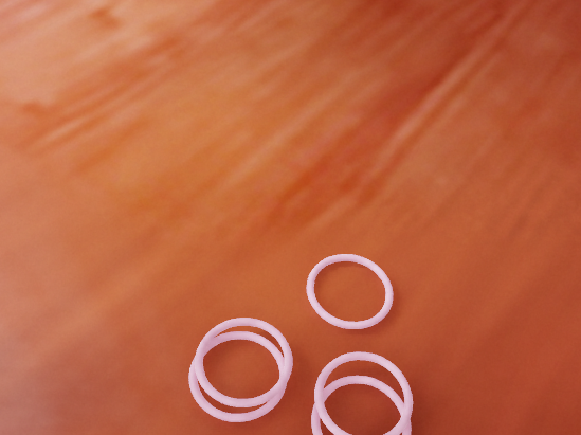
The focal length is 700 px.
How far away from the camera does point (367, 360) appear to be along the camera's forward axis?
145 mm

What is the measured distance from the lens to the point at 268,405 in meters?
0.137

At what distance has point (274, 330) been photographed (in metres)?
0.147

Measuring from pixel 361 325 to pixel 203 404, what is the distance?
38 mm

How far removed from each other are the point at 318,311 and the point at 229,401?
3.0 centimetres

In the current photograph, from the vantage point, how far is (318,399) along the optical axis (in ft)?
0.448

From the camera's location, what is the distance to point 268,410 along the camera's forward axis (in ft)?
0.449

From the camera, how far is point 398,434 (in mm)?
133

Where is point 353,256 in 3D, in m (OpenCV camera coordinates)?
(0.015, 0.009, 0.164)

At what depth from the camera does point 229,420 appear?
13.5 centimetres

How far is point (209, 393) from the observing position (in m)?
0.137

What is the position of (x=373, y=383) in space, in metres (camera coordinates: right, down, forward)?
(0.017, 0.034, 0.142)

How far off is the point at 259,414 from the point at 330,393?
0.015 meters

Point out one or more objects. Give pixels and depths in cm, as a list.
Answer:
- pink rubber band (325, 418): 13.4 cm
